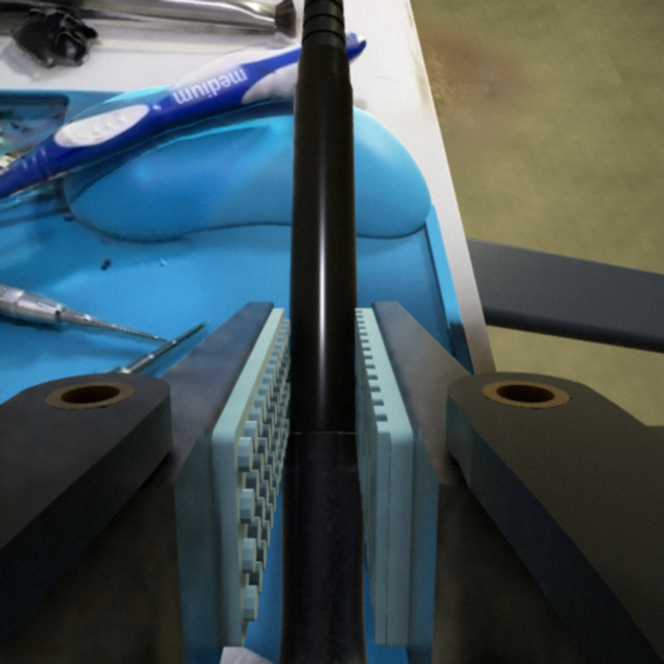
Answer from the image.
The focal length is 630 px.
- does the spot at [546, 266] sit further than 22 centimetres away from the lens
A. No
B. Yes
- B. Yes
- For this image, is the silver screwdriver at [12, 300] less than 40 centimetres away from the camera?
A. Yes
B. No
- A. Yes
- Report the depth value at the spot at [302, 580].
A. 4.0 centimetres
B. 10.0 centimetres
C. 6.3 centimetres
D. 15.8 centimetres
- B. 10.0 centimetres
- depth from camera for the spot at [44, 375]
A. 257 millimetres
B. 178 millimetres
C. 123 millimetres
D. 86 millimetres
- B. 178 millimetres
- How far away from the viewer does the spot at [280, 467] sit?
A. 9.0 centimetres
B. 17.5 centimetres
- A. 9.0 centimetres
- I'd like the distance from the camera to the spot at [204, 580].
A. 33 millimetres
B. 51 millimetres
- B. 51 millimetres
